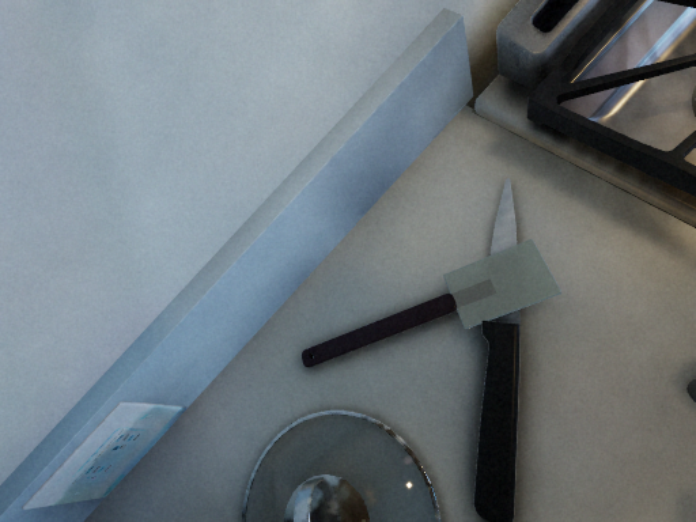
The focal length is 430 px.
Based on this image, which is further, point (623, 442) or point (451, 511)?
point (451, 511)

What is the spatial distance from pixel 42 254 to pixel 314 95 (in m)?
0.22

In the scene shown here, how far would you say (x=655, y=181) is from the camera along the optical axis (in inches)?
13.67

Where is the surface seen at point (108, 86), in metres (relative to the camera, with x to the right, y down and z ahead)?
(-0.132, -0.096, 0.236)

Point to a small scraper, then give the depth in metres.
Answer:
(475, 283), 0.373 metres

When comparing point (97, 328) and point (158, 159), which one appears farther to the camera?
point (97, 328)

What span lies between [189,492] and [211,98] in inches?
14.10

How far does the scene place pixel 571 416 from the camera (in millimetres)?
324

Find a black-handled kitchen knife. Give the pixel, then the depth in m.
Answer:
(491,476), 0.313 m

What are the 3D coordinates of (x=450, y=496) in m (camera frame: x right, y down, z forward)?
(0.080, 0.184, 0.333)

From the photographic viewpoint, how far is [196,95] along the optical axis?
0.27 metres

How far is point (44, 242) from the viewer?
0.866ft

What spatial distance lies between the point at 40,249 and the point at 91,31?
0.13 metres

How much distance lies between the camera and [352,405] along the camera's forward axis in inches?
15.13

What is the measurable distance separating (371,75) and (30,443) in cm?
42.1

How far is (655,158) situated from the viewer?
32.4 centimetres

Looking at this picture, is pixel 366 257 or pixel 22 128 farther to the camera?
pixel 366 257

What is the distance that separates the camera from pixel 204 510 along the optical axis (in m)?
0.40

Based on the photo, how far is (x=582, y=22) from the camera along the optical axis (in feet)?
1.27
